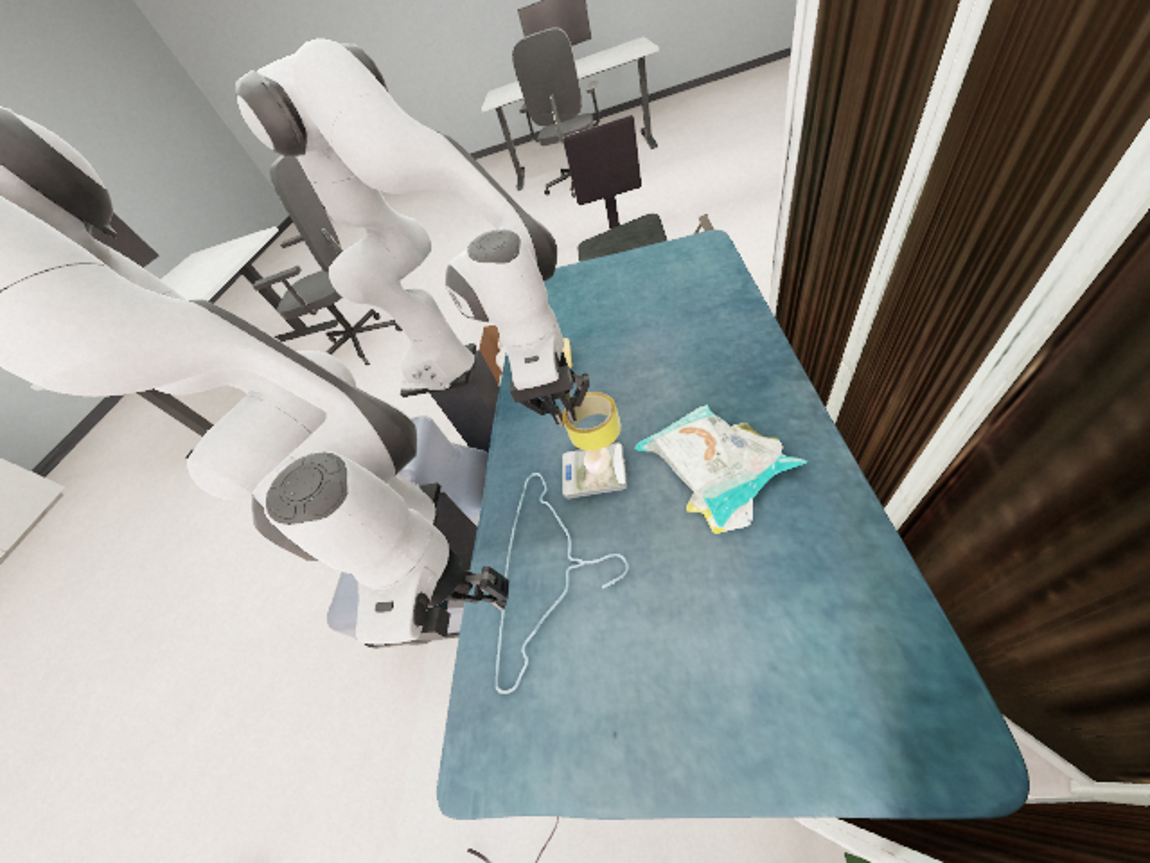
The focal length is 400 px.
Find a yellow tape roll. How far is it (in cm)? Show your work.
Pixel: (602, 430)
Opposite edges: (568, 434), (615, 410)
Size in pixels = √((615 - 568)² + (434 - 410)²) = 53 px
Physical size ≈ 9.7 cm
Distance from the camera = focal length × physical size / size in pixels = 400 × 9.7 / 53 = 73.2 cm
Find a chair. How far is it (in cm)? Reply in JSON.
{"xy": [615, 168], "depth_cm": 198.5}
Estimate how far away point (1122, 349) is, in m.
0.404
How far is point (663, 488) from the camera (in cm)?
76.6
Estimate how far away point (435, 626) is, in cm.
42.0
